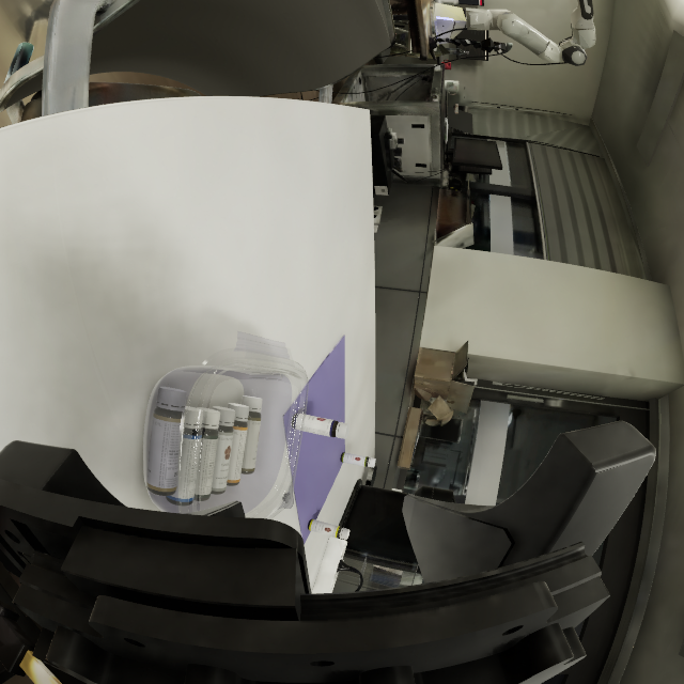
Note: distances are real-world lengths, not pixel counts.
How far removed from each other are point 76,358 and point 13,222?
86 mm

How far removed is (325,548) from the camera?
77.1 centimetres

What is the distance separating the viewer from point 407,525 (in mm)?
140

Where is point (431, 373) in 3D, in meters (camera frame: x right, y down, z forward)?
(0.495, 0.175, 1.900)

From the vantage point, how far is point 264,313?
0.38 metres

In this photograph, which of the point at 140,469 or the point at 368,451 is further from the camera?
the point at 368,451

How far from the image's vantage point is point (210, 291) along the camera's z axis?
0.919 feet

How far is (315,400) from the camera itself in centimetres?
56.2

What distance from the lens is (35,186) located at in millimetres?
117

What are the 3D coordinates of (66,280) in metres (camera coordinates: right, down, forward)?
(-0.152, -0.034, 0.150)

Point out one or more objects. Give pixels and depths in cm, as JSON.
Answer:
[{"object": "white bottle", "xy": [321, 423], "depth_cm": 46.5}, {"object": "flat carton", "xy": [412, 434], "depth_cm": 178.8}, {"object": "open carton", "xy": [439, 372], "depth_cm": 189.3}, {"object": "clear container", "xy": [261, 385], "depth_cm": 26.6}]

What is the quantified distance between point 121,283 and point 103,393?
0.231 ft

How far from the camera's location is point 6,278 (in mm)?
113

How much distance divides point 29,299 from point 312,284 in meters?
0.39

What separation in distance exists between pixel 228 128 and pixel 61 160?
164mm

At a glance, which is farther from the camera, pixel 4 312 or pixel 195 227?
pixel 195 227

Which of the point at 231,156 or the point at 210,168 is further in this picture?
the point at 231,156

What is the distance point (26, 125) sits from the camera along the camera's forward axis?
0.324 feet
